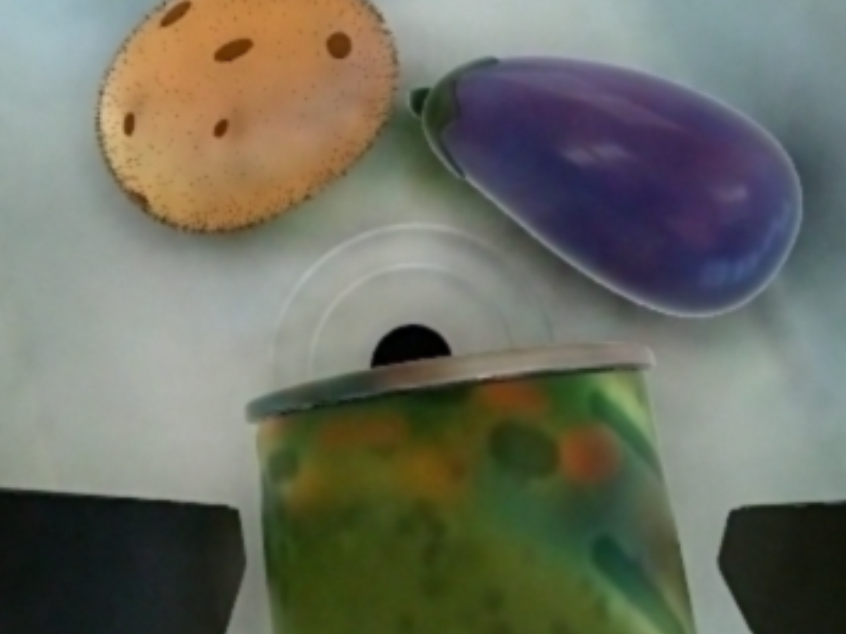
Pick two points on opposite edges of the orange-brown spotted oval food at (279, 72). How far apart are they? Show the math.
Real size ≈ 5.9 cm
Edge pixels: (116, 175), (379, 10)
Size in the image = √((379 − 116)² + (175 − 10)²) = 310 px
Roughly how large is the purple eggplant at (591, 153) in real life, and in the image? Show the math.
Real size ≈ 7.0 cm
Edge pixels: (448, 71), (784, 263)
Size in the image = √((784 − 448)² + (263 − 71)²) = 387 px
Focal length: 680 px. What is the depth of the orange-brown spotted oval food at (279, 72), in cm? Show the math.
Depth = focal length × real size ÷ size in the image = 680 × 5.9 ÷ 310 = 12.9 cm
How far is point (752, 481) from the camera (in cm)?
14.1
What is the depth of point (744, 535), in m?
0.098
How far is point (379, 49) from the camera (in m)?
0.126
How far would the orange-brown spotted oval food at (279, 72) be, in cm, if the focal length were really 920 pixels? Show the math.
Depth = focal length × real size ÷ size in the image = 920 × 5.9 ÷ 310 = 17.5 cm
